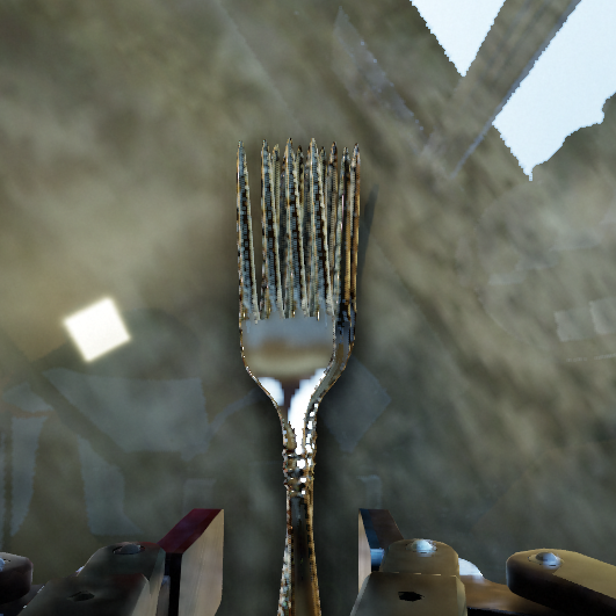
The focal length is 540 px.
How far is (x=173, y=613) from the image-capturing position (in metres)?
0.09

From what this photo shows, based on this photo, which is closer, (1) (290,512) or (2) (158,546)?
(2) (158,546)

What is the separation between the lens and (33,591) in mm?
88

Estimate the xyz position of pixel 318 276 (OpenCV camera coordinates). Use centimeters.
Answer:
(0.3, -0.8, 14.4)

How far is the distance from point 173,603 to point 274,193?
0.09 m

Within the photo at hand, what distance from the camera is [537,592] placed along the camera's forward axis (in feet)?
0.25

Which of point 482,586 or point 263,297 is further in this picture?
point 263,297

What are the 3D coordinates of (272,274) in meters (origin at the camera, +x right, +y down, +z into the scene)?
(-0.009, -0.009, 0.143)

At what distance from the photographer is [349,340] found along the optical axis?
149 millimetres

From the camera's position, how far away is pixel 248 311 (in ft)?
0.47

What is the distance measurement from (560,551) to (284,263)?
3.80 inches

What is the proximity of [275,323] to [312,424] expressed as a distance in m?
0.03

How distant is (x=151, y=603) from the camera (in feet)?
0.24

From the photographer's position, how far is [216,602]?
0.405 ft

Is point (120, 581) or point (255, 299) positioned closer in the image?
point (120, 581)

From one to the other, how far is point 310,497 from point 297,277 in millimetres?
56

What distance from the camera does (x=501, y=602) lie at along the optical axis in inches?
3.14
